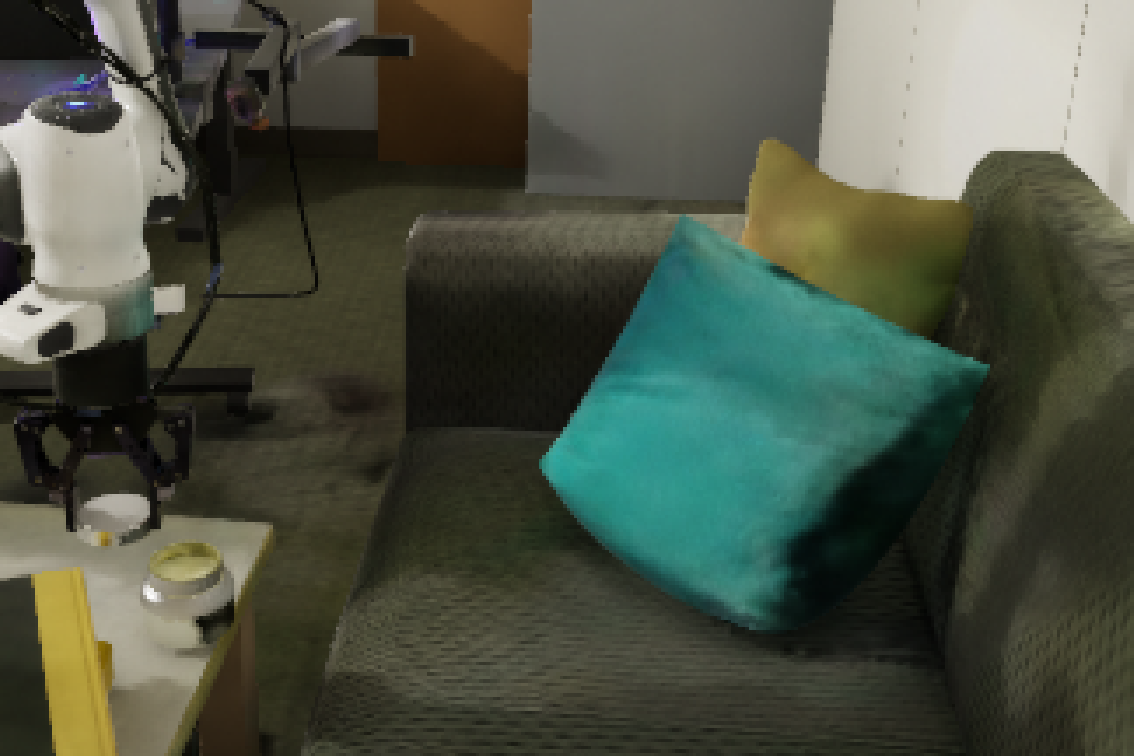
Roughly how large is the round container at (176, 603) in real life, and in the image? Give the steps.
True span: about 8.9 cm
Opposite edges: (187, 542), (187, 646)
Apparent span = 646 - 542 = 104 px
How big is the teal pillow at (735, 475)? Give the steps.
True span: about 30.1 cm
Opposite edges: (674, 598), (828, 290)
Apparent span = sqrt((828 - 674)^2 + (598 - 290)^2) = 344 px
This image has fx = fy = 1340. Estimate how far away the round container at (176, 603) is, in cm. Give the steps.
Distance = focal length * true span / apparent span = 1340 * 8.9 / 104 = 114.7 cm
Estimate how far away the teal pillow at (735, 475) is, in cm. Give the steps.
Distance = focal length * true span / apparent span = 1340 * 30.1 / 344 = 117.2 cm
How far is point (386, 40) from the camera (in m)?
1.614
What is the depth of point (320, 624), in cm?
187.0
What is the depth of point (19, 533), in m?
1.268
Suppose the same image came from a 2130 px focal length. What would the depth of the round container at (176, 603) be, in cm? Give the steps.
Distance = focal length * true span / apparent span = 2130 * 8.9 / 104 = 182.3 cm
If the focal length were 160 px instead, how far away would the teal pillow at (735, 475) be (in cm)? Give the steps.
Distance = focal length * true span / apparent span = 160 * 30.1 / 344 = 14.0 cm
